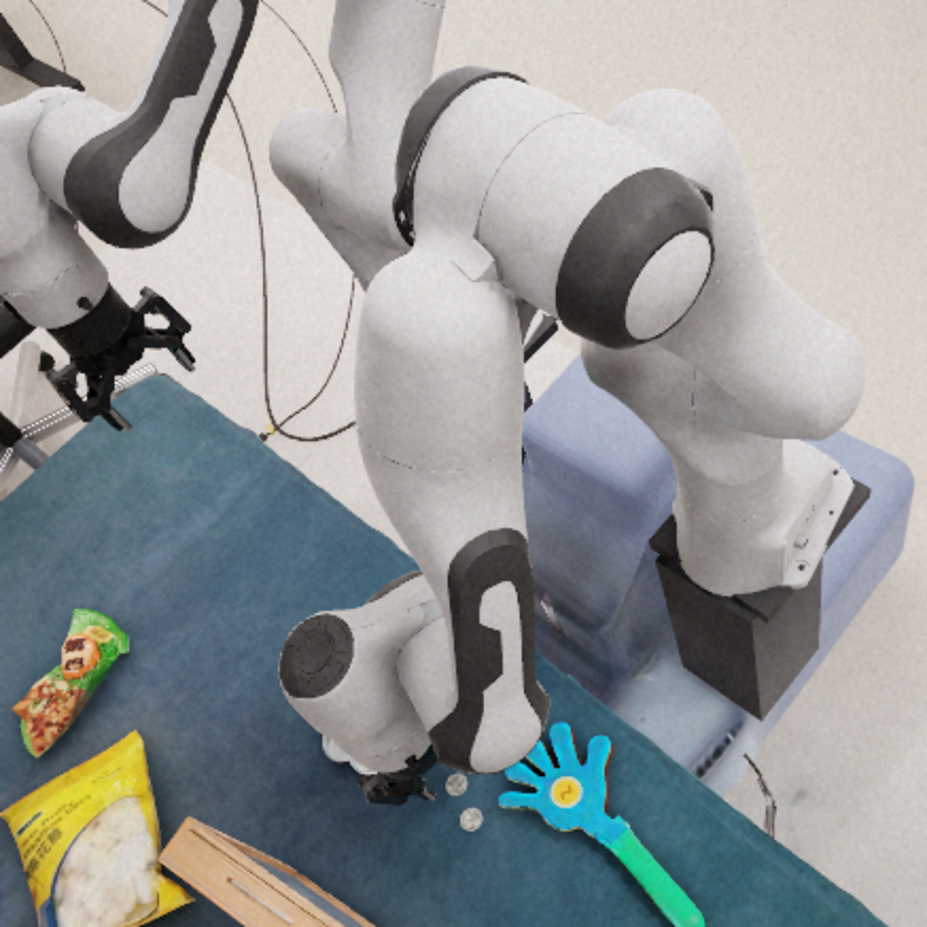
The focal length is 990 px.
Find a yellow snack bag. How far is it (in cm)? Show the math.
Location: (75, 883)
Edges: (27, 881), (161, 839)
Span in the image = √((161 − 27)² + (881 − 839)²) = 140 px
Actual span ≈ 16.3 cm
Distance from the camera = focal length × actual span / span in the image = 990 × 16.3 / 140 = 115.3 cm
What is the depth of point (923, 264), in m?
2.17
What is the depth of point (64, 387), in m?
0.97
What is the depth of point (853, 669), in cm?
175.5
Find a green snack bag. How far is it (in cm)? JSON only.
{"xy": [71, 686], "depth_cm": 124.2}
